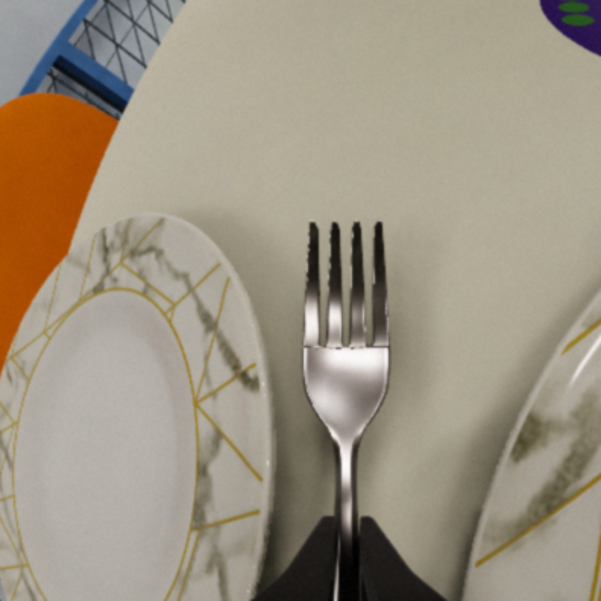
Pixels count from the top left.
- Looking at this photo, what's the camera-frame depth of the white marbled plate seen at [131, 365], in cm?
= 20.6
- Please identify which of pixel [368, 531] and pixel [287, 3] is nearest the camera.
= pixel [368, 531]
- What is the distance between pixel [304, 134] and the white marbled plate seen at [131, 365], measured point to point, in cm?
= 13.9
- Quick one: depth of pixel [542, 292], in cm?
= 13.0
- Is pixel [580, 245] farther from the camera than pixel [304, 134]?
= no
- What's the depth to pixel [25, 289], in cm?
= 64.1
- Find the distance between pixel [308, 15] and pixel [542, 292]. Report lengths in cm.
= 24.7
